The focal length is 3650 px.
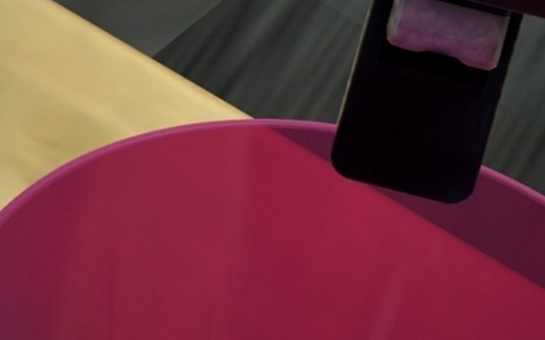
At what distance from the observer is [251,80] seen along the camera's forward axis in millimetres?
2287

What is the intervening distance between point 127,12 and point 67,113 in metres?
1.564

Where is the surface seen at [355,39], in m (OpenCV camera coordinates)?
(0.053, -0.083, 2.334)

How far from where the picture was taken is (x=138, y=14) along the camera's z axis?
231.4 cm

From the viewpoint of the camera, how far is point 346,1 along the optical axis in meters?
2.362

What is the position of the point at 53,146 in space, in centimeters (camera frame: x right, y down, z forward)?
(-4.5, -0.5, 74.5)

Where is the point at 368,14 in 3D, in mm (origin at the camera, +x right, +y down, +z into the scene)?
(14, -23, 547)

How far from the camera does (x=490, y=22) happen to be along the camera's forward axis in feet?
1.724

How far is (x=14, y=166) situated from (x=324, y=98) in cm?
155.0

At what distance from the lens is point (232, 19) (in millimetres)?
2327

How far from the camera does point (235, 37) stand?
231.5 cm

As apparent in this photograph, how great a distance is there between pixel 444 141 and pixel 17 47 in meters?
0.233

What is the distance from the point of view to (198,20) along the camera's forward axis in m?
2.321

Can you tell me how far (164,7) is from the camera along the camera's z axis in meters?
2.324

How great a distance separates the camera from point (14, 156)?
74.1cm
